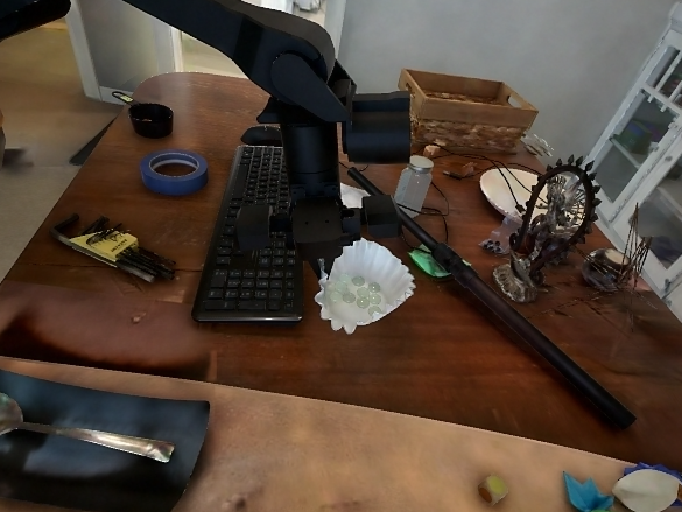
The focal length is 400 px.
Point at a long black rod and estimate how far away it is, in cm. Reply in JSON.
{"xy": [557, 358], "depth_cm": 53.1}
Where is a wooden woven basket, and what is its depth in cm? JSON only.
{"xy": [492, 125], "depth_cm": 98.0}
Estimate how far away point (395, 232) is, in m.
0.450
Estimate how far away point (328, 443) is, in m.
0.421
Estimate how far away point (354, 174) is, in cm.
72.7
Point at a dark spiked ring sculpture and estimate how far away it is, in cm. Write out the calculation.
Pixel: (514, 286)
Edge pixels: (521, 301), (580, 168)
Size in the image = √((580 − 521)² + (301 − 168)²) = 145 px
Actual size ≈ 21.7 cm
Depth = focal length × actual size / size in the image = 400 × 21.7 / 145 = 59.9 cm
